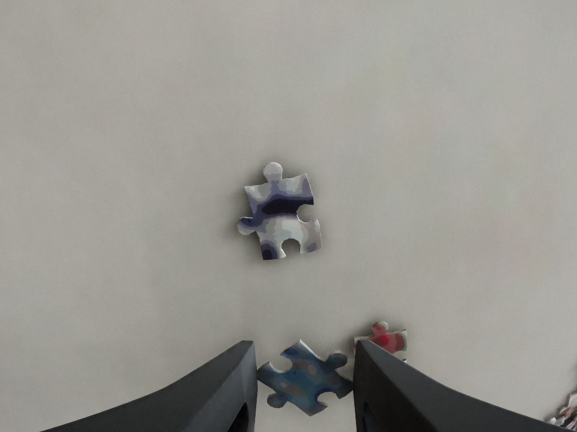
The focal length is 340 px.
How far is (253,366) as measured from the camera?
7.0 cm

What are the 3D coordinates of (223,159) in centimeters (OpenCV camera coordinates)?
(-1.6, -1.4, 8.3)

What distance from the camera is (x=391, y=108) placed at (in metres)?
0.077

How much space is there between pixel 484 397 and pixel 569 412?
6.6cm

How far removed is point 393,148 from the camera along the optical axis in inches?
3.14

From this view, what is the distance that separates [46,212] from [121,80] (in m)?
0.049

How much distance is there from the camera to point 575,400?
0.100 m

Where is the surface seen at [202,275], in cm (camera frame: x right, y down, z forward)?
(-2.4, 1.7, 9.1)

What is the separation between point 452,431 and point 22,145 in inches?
4.92

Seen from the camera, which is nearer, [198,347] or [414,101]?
[414,101]

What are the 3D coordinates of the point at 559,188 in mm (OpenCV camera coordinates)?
(82, -8, 79)

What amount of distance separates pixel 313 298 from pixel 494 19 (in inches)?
3.68

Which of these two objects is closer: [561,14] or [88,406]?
[561,14]

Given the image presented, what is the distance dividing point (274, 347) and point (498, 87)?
0.098 metres

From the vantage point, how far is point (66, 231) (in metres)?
0.090

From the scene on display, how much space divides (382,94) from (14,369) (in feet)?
0.611

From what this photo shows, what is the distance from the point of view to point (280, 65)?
2.99 inches

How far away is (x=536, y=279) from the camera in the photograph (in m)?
0.087

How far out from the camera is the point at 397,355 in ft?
0.313

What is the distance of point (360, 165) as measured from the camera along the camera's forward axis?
8.1 cm
